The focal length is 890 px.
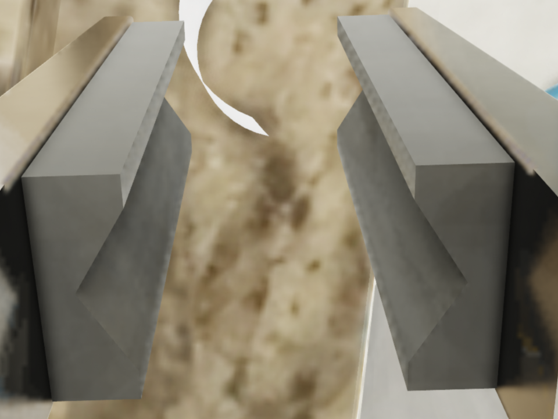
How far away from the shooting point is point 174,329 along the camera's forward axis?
197 mm

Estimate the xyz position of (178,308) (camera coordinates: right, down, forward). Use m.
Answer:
(-0.022, 0.022, 0.198)

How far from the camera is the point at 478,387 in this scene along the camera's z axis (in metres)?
0.07

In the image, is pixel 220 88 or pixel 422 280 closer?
pixel 422 280

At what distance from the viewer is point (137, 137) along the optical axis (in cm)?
7.7

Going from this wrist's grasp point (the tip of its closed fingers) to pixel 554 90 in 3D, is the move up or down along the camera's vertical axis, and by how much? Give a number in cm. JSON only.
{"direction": "up", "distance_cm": 3.0}

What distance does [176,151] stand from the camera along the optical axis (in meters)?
0.12

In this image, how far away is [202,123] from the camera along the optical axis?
7.85 inches

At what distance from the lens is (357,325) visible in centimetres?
19.8

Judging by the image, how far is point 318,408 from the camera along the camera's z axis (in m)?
0.20

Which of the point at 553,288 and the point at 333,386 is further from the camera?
the point at 333,386

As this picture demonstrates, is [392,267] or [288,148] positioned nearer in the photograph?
[392,267]

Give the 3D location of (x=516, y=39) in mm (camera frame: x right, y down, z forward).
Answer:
(97, -69, 364)

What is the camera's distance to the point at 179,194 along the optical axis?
0.11 meters

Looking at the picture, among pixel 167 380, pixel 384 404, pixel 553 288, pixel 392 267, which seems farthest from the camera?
pixel 384 404

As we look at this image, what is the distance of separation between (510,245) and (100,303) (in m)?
0.03

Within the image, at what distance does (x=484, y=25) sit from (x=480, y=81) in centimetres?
29.0

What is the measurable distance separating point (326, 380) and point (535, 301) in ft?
0.45

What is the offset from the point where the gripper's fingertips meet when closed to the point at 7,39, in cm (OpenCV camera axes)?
(-5.2, -1.6, 4.5)

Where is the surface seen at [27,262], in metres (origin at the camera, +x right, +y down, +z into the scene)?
(-0.019, 0.004, 0.067)

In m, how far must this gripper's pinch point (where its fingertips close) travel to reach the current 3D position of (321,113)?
0.07

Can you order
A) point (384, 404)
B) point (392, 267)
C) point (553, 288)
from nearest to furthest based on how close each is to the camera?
1. point (553, 288)
2. point (392, 267)
3. point (384, 404)

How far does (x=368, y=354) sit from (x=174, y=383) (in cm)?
8.9

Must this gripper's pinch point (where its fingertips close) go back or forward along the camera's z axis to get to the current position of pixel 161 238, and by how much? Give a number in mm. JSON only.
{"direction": "back", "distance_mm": 35}

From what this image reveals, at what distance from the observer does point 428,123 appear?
3.05 inches
